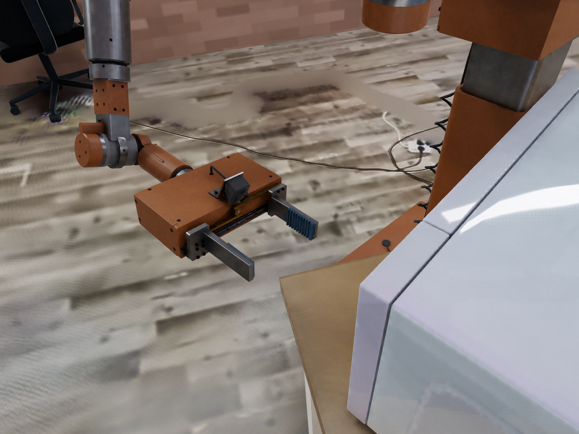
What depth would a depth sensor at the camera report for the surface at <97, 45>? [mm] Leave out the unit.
525
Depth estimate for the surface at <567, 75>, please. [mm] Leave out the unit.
528
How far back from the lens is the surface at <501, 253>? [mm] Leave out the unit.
331
